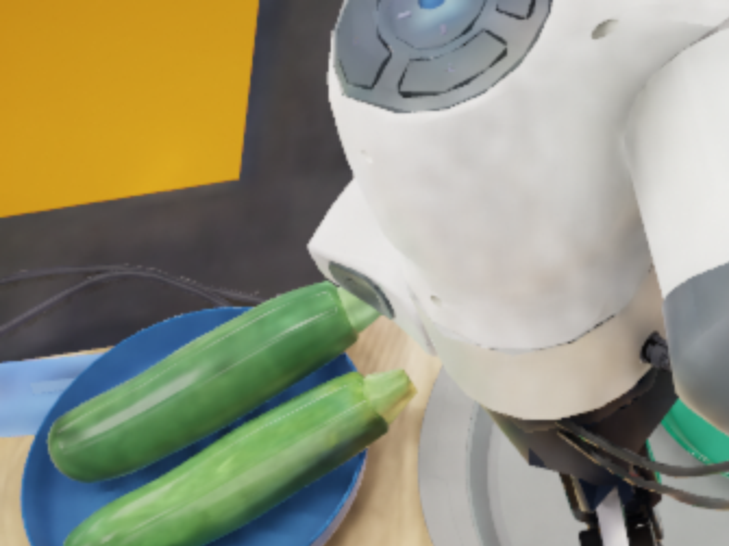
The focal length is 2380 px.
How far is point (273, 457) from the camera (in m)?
1.15
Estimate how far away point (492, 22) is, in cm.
67.0
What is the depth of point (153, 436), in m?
1.19
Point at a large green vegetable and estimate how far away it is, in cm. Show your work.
Pixel: (209, 492)
Edges: (218, 439), (262, 515)
Span in the image = √((262 - 218)² + (515 - 439)²) = 88 px
Actual span ≈ 4.3 cm
Distance = focal length × actual span / span in the image = 2380 × 4.3 / 88 = 116.3 cm
